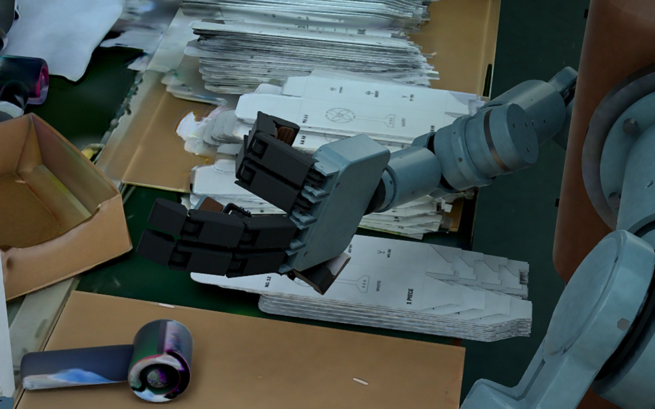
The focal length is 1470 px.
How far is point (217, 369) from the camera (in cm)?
142.2
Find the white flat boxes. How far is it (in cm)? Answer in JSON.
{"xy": [501, 307], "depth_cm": 149.0}
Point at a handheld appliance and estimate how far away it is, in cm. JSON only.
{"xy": [164, 367], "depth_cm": 135.8}
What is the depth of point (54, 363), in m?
1.37
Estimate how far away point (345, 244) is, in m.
1.28
